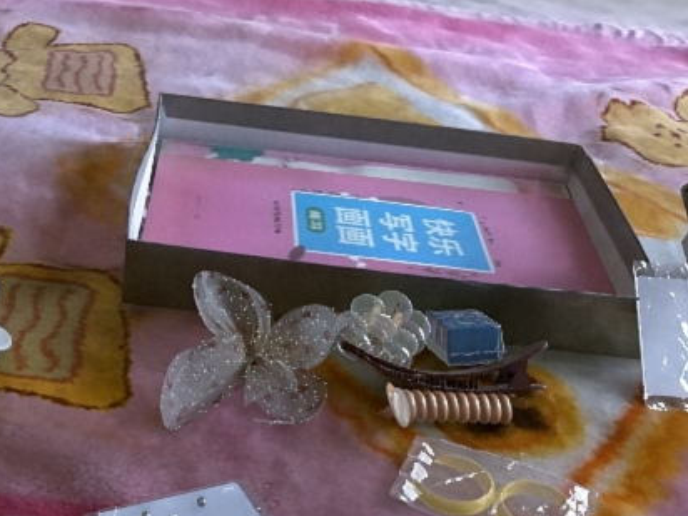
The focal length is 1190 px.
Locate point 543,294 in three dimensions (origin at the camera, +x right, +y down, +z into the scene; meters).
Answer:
(0.112, 0.021, 0.689)

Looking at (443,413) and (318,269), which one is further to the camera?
(318,269)

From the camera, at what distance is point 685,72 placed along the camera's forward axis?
1.220m

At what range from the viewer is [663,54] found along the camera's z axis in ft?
4.169

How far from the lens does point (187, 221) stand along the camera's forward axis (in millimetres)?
761

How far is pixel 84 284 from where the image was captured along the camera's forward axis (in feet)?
2.267

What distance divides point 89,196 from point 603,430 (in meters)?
0.362

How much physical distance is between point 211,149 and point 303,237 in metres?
0.141

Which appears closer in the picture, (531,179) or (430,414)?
(430,414)

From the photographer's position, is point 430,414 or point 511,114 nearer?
point 430,414

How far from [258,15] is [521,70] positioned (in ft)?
0.846

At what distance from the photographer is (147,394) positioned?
23.83 inches

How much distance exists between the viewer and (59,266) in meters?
0.705

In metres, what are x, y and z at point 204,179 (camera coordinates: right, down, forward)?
(-0.096, -0.054, 0.818)

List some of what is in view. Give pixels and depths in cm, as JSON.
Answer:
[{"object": "yellow hoop earrings", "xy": [461, 483], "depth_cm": 56.7}, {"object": "white card", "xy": [672, 354], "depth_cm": 68.0}, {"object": "sheer hair accessory", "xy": [283, 379], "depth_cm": 61.0}]

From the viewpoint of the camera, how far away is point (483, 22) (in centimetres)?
125.7

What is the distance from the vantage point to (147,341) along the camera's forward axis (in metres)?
0.647

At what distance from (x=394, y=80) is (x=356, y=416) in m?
0.524
